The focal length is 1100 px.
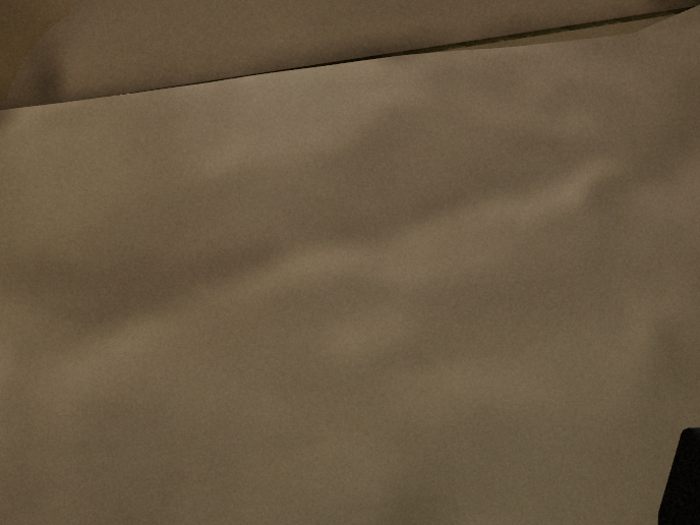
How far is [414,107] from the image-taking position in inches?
9.67

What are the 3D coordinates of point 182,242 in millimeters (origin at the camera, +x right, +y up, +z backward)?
(-34, 4, -225)

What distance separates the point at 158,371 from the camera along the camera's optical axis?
0.21 m

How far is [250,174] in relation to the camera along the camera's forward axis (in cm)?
23.3

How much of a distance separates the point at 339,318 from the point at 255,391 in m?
0.02

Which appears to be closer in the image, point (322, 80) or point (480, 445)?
point (480, 445)

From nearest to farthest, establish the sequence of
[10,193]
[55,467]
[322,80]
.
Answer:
1. [55,467]
2. [10,193]
3. [322,80]

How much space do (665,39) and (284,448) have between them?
135mm

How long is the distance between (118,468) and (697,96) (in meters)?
0.16

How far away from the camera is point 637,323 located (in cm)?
23.4

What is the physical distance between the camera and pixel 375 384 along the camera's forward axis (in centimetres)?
22.0

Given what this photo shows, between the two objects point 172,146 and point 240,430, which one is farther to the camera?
point 172,146

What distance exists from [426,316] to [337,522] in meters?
0.05

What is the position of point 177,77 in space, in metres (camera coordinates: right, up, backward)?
(-0.039, 0.041, -0.244)

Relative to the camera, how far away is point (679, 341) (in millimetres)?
234

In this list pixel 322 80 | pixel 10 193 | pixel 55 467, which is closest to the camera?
pixel 55 467

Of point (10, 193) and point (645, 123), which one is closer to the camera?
point (10, 193)

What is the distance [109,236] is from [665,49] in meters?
0.14

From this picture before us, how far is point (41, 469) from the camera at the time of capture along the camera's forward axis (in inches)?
7.97

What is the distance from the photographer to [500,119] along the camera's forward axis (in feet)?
0.82

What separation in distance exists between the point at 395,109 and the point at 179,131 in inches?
1.90

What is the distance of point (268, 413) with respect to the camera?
0.21m

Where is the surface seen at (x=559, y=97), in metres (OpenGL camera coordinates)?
(0.048, 0.038, -0.253)
